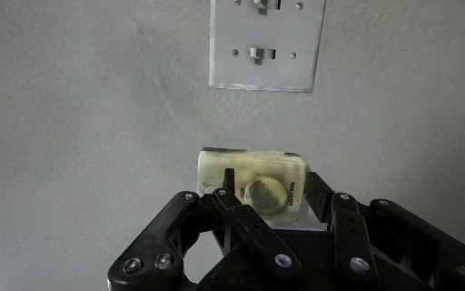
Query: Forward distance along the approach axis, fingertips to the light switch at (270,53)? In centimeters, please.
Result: Still 7.8 centimeters.
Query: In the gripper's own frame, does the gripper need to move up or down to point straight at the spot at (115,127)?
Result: Move the gripper up.
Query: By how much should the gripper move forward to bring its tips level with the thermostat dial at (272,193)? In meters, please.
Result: Roughly 0.034 meters.
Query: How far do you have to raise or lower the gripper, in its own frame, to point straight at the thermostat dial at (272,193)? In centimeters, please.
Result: It's 3.2 centimeters down.
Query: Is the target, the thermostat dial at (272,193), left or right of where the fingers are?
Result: Right, I think.
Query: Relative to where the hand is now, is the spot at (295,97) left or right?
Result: Right, I think.
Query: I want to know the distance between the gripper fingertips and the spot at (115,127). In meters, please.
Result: 0.187 meters away.
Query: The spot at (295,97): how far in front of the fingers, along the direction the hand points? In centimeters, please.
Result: 8.2 centimeters in the pointing direction.
